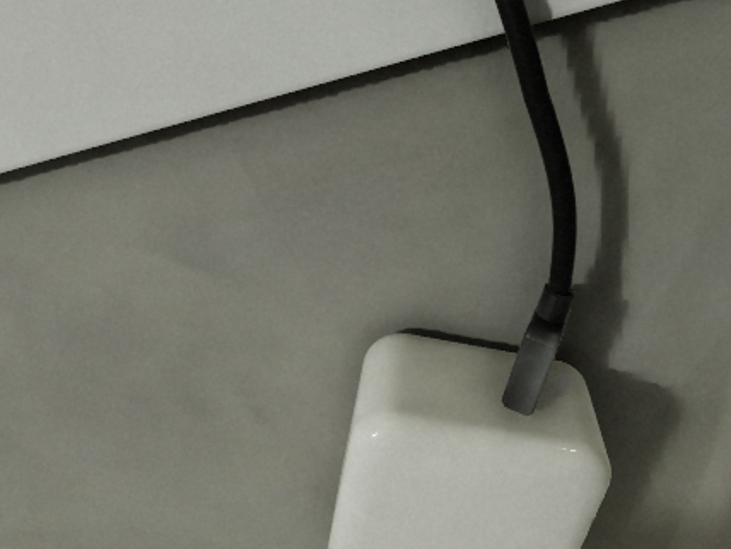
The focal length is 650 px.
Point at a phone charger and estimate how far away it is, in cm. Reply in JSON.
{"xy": [470, 517], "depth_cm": 11.0}
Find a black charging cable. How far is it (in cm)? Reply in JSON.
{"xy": [537, 103], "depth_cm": 9.2}
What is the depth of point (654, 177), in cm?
11.3
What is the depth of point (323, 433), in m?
0.140
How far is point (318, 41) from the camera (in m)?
0.096
